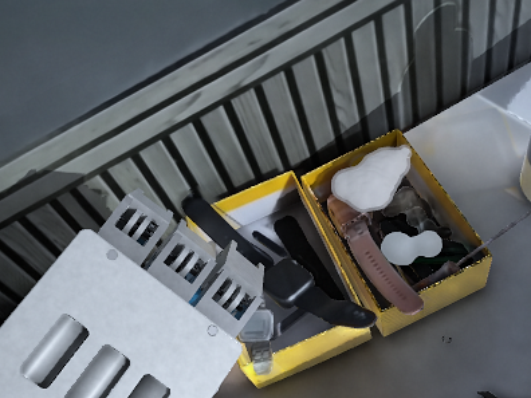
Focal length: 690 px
Give me the range from the camera to the black smartwatch. Measure in millimeters.
~570 mm
length the white rounded blob near x=378, y=168 please
Measure in millimeters.
~67 mm
Which of the pink watch near x=400, y=295 and the yellow box near x=266, y=207 is at the greater distance from the camera?
the yellow box
How far is the pink watch near x=400, y=295 to the white rounded blob near x=378, y=168? Measure in millimeters.
~117 mm
